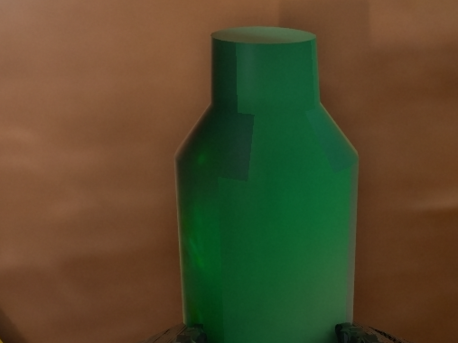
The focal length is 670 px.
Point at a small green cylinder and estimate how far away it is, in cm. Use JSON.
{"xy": [273, 198], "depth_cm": 9.1}
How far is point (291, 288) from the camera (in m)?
0.096
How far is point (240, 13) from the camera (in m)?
0.118
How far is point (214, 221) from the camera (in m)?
0.095
